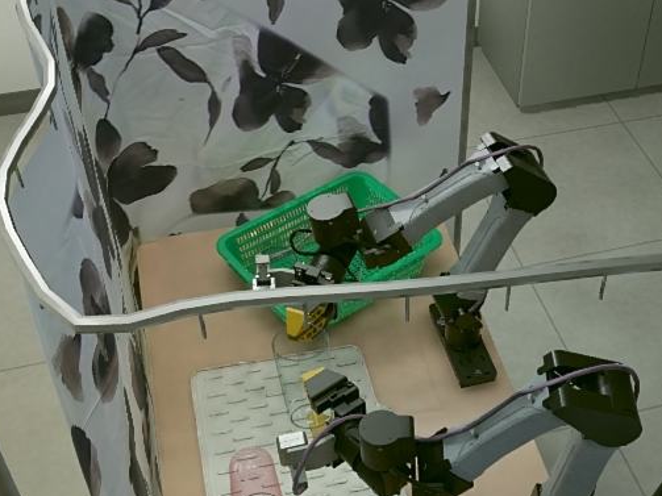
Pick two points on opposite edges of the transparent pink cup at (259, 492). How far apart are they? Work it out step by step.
Physical span ≈ 7.7 cm
Opposite edges: (230, 494), (281, 491)
Span in the image = sqrt((281 - 230)^2 + (494 - 491)^2) = 51 px
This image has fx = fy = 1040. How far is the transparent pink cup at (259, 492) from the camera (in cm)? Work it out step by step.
Distance from the camera = focal length * physical span / span in the image = 1040 * 7.7 / 51 = 157.0 cm
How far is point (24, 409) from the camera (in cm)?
269.9
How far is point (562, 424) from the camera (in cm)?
129.1
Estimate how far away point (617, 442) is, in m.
1.299
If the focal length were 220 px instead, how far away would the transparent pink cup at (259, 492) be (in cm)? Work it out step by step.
Distance from the camera = focal length * physical span / span in the image = 220 * 7.7 / 51 = 33.2 cm
